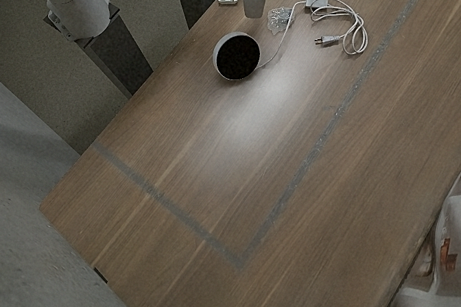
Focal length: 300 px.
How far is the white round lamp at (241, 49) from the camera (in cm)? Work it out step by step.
Actual size: about 11.8 cm
Endpoints: (219, 72), (253, 38)
Apparent size = sqrt((253 - 219)^2 + (72 - 38)^2) = 48 px
Distance = focal length * actual size / apparent size = 300 * 11.8 / 48 = 73.8 cm
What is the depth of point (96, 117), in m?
1.837
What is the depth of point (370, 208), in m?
0.654
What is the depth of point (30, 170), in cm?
98.0
